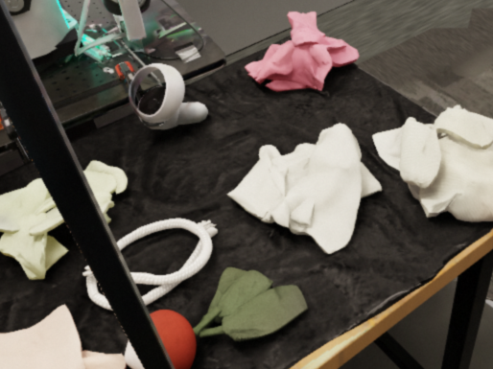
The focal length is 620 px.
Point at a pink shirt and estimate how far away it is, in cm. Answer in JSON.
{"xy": [299, 55], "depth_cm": 107.2}
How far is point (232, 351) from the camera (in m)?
0.76
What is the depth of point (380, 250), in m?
0.85
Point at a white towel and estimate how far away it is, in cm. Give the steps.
Location: (325, 172)
Edge pixels: (283, 226), (347, 125)
Apparent size = sqrt((347 - 283)^2 + (226 - 125)^2) = 120 px
Physical size: about 17.7 cm
Depth = focal length * physical size / apparent size = 620 * 17.7 / 120 = 91.5 cm
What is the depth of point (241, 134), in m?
1.04
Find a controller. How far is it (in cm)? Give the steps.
Location: (167, 102)
Edge pixels: (140, 119), (184, 85)
Apparent size = sqrt((184 - 140)^2 + (119 - 85)^2) = 56 px
Physical size: about 9.0 cm
Depth = focal length * physical size / apparent size = 620 * 9.0 / 56 = 99.6 cm
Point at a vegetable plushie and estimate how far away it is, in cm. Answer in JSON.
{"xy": [239, 315], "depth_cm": 76.5}
